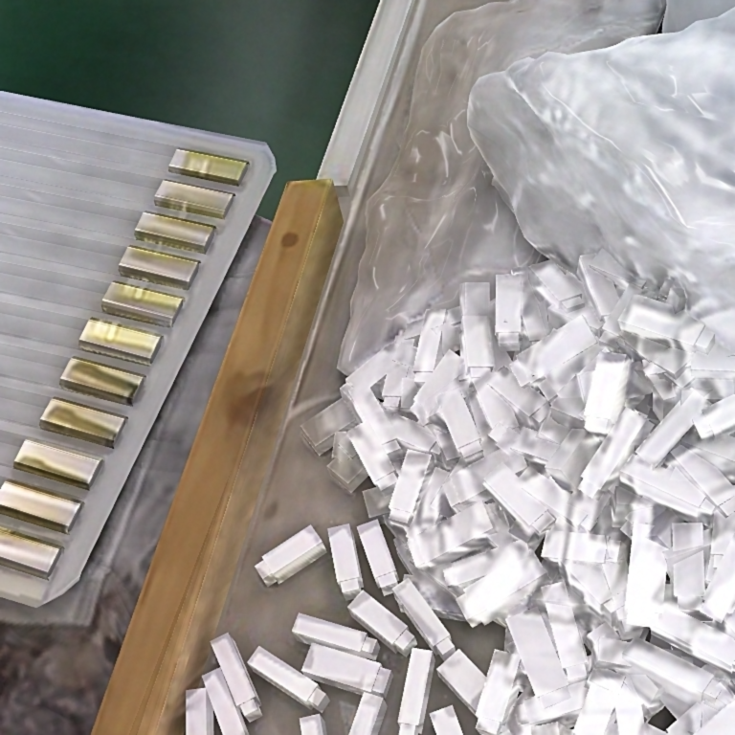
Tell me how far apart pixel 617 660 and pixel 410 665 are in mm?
62

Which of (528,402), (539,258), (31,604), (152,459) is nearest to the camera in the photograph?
(528,402)

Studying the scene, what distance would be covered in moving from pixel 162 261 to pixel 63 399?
0.10 metres

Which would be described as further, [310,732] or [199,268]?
[199,268]

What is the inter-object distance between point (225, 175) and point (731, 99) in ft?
1.37

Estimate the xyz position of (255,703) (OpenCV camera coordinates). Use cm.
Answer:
(-3.4, 10.1, 37.1)

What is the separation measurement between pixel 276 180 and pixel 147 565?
76.9 cm

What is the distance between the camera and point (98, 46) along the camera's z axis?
1.48m

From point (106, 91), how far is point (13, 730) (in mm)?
987

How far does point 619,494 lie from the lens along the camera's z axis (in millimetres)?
353

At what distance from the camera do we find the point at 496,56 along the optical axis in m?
0.48

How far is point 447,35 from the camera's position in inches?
19.59

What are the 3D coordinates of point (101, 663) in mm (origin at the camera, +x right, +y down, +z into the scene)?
(-131, 146, 606)

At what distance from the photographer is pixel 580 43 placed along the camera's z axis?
471mm

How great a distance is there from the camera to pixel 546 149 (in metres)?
0.38

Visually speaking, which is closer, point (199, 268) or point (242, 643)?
point (242, 643)

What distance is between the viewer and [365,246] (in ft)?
1.53

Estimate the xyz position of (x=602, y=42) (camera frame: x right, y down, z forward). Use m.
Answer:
(0.089, -0.123, 0.466)

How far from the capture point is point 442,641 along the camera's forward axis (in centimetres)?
37.2

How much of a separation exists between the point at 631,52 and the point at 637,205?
54mm

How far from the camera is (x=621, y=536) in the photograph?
0.36m

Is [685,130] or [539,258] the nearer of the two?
[685,130]

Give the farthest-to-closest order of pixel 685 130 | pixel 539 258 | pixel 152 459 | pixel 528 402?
pixel 152 459 → pixel 539 258 → pixel 528 402 → pixel 685 130
